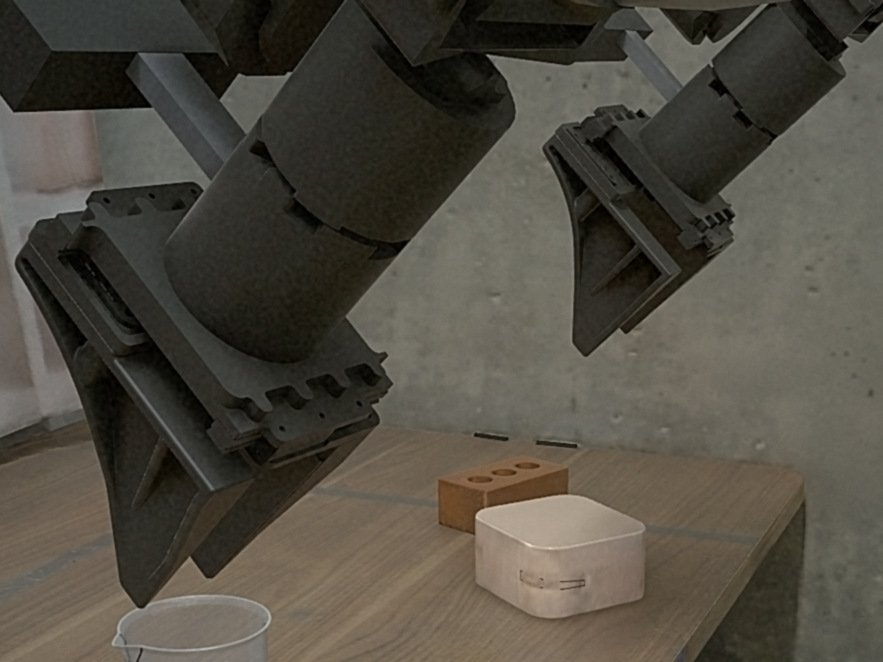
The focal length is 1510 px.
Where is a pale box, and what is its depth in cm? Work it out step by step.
Position in the image: (581, 544)
Edges: (475, 556), (645, 556)
Apparent span = 645 − 475 = 170 px
True span ≈ 12.3 cm
Depth = focal length × true span ÷ apparent span = 1510 × 12.3 ÷ 170 = 109.3 cm
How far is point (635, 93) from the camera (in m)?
1.369
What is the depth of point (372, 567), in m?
1.129
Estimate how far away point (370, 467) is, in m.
1.391
